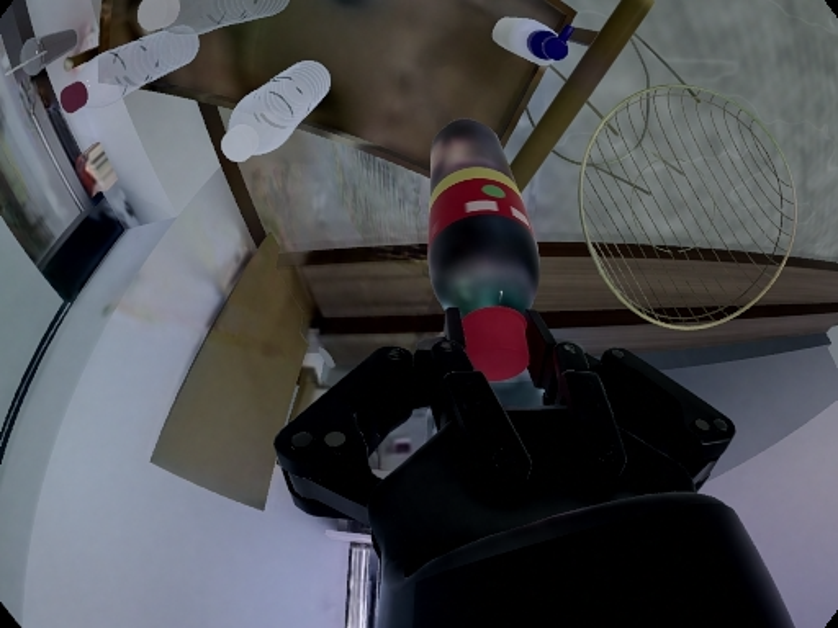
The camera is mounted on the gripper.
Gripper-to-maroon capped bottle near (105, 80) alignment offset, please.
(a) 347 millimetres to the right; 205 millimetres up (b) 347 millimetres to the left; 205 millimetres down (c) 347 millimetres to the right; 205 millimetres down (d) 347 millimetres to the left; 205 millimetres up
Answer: (d)
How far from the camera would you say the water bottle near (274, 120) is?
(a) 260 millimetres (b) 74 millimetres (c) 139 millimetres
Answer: (a)
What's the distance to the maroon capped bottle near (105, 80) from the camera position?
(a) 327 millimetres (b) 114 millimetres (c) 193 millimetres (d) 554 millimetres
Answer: (c)
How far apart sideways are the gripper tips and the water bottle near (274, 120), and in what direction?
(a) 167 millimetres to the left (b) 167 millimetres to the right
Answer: (a)
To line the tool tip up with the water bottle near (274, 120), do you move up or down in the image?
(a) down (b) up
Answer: (b)
